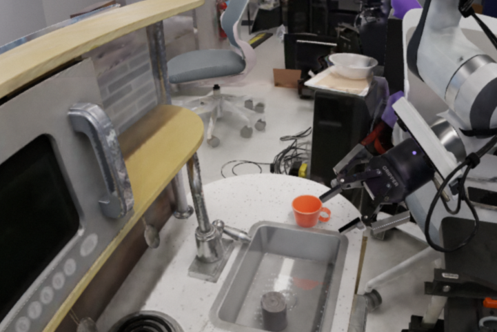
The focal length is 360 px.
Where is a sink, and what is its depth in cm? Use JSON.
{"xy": [256, 264], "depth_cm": 69.2}
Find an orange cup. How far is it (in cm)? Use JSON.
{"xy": [313, 206], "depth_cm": 71.2}
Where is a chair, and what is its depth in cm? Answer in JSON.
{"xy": [224, 67], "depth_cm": 194.7}
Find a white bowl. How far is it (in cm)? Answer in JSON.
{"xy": [337, 60], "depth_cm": 157.3}
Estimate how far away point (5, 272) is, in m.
0.20
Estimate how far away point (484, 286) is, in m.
0.34
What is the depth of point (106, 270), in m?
0.53
